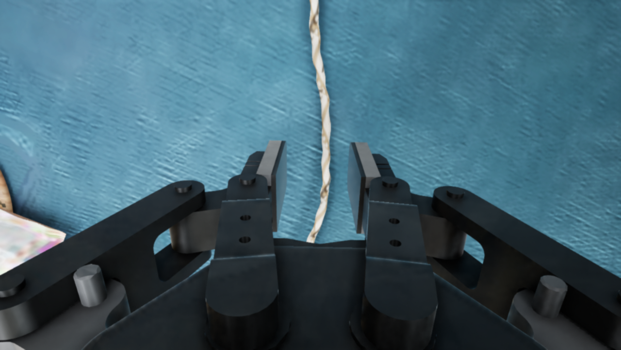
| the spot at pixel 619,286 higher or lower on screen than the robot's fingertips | lower |
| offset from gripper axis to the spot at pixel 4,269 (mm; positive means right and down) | [-176, 75] |
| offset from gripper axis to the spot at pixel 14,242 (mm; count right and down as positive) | [-174, 64] |
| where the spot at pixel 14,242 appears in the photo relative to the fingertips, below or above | below |
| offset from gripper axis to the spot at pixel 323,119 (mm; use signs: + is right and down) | [3, -5] |
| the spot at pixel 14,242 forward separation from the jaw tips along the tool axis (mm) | 38 |
